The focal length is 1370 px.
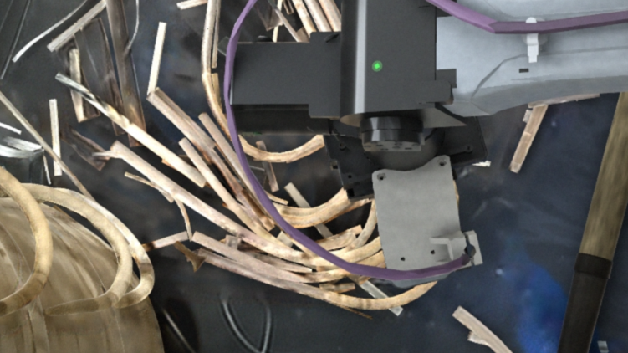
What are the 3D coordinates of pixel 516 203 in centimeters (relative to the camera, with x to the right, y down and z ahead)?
(15.8, 2.1, 107.4)

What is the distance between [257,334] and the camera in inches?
42.26

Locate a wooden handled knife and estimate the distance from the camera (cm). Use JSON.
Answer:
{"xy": [620, 178], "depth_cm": 104.1}

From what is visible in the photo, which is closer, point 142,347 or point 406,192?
point 406,192

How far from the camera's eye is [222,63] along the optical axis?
1105mm

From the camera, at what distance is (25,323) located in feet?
2.517

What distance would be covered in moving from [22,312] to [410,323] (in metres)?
0.384

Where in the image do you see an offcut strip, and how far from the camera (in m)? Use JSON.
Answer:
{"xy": [516, 160], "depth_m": 1.073}

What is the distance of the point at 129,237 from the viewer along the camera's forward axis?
3.535 ft

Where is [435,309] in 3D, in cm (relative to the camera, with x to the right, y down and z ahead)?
(9.4, 10.3, 106.7)

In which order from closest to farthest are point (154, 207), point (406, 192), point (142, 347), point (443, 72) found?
point (443, 72) < point (406, 192) < point (142, 347) < point (154, 207)

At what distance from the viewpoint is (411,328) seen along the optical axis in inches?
41.98

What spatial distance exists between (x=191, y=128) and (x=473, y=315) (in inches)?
10.38

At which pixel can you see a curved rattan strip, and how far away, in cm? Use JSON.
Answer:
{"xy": [159, 178], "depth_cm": 101.3}

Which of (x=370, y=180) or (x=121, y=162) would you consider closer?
(x=370, y=180)

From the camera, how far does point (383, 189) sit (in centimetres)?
88.9

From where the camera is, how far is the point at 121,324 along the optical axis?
975mm

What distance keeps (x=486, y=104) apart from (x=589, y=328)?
0.367 meters

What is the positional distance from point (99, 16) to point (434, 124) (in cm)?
44.1

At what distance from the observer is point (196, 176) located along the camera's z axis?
106.4cm
